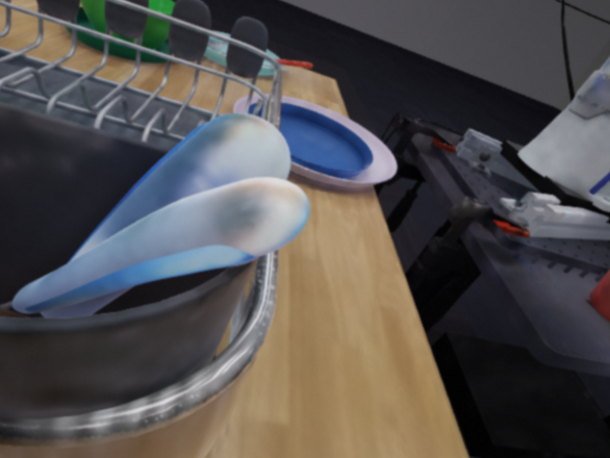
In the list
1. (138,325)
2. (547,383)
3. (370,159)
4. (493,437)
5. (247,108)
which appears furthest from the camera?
(547,383)

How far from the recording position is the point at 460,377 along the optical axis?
1139 mm

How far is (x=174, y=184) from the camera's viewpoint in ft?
0.264

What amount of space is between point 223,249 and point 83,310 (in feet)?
0.232

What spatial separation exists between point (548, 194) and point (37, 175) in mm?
586

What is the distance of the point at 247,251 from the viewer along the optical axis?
6.0 centimetres

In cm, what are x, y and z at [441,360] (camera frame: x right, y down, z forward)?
(46.6, 44.9, 123.7)

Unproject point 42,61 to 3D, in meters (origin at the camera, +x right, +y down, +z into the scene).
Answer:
(-0.250, -0.159, 0.327)

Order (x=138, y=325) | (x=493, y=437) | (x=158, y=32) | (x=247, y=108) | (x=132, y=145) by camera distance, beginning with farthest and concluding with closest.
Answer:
(x=493, y=437)
(x=158, y=32)
(x=247, y=108)
(x=132, y=145)
(x=138, y=325)

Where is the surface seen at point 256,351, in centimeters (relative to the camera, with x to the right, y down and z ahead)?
(-1.3, 3.3, 9.7)

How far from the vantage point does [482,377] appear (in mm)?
1147

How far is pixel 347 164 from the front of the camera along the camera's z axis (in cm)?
48.9

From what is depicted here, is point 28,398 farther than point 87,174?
No

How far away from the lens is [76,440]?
0.226ft

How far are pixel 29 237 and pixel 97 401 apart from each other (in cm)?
6.6

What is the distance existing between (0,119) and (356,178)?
1.368 feet

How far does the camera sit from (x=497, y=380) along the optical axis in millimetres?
1159

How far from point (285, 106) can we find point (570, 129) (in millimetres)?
404

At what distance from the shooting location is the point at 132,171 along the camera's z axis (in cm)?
9.6

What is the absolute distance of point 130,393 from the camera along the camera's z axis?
7.3 centimetres

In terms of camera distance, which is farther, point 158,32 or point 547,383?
point 547,383

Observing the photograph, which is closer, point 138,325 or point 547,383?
point 138,325

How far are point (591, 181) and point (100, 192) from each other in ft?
1.956
